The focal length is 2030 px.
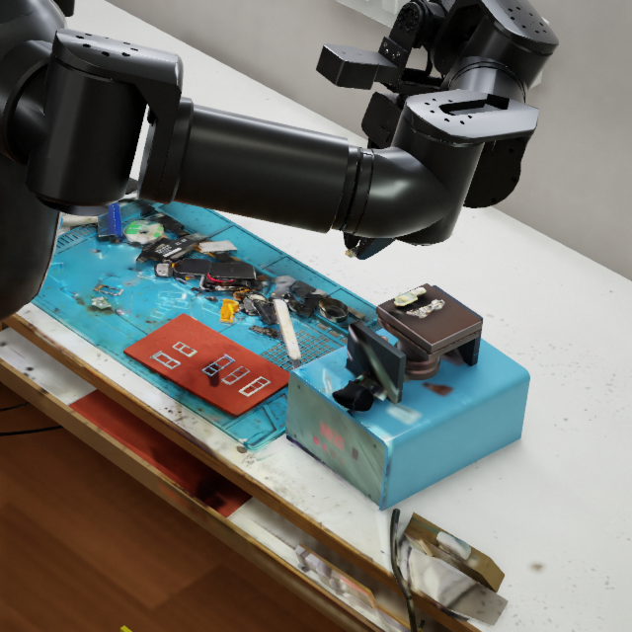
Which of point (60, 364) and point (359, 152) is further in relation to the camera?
point (60, 364)

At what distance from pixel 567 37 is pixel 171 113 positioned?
889 millimetres

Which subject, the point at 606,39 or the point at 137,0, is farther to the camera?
the point at 137,0

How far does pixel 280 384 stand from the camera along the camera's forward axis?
89.89 inches

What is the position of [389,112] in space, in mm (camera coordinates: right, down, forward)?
(76, -209, 2083)

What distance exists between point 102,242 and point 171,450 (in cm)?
36.1

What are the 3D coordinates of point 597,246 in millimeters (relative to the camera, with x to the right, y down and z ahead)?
(352, -87, 2529)

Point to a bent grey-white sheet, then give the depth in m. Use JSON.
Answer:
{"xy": [438, 581], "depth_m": 2.046}

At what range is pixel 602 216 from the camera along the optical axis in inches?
98.58

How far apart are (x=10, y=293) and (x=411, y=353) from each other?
0.472m

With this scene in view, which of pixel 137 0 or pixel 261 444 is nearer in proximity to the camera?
pixel 261 444

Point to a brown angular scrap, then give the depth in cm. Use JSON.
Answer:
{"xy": [470, 567], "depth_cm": 205.3}

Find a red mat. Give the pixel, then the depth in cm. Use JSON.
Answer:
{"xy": [198, 336], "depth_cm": 234.9}

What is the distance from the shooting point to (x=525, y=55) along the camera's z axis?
195.0 cm

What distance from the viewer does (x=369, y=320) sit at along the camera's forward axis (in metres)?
2.406

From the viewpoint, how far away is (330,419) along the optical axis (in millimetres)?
2144

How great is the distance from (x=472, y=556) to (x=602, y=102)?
0.646 metres

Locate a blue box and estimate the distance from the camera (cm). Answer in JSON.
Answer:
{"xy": [448, 413], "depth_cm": 212.9}

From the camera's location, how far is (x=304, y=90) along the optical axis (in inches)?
110.11

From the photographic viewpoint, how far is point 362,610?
6.802ft

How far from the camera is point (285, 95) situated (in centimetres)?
282.8
